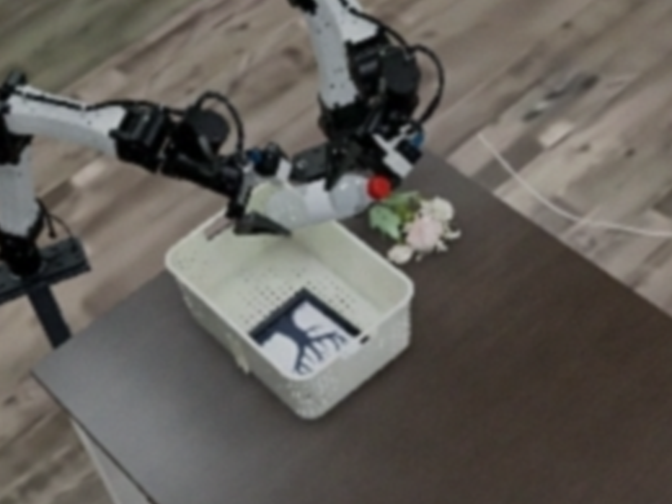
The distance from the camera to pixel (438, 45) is 3.75 metres.
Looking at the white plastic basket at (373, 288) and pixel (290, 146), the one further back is pixel (290, 146).
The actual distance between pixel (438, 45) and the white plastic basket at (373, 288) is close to 1.71 metres.
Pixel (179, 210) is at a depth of 3.47 metres.
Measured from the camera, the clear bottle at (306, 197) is 1.97 metres away.
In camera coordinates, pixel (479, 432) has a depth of 2.05 metres.
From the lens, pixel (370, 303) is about 2.22 metres away.
